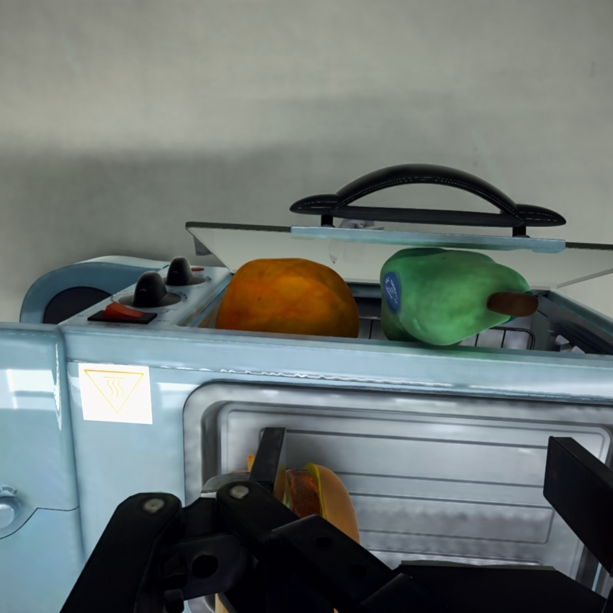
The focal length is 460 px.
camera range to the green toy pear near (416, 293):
21.2 centimetres
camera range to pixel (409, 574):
8.7 centimetres
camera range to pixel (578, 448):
13.9 centimetres
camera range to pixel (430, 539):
25.0 centimetres
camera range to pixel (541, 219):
22.6 centimetres
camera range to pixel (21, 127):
39.2 centimetres
